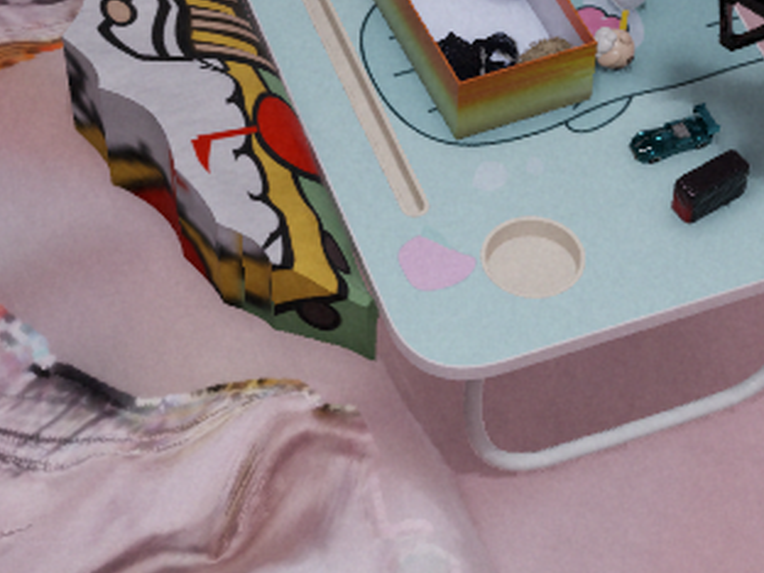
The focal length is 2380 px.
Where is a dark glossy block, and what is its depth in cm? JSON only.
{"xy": [706, 189], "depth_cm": 190.3}
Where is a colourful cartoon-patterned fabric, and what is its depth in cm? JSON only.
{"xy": [160, 99], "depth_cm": 190.4}
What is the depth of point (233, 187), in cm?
188.3
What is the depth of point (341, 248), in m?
1.909
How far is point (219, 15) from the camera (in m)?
1.993
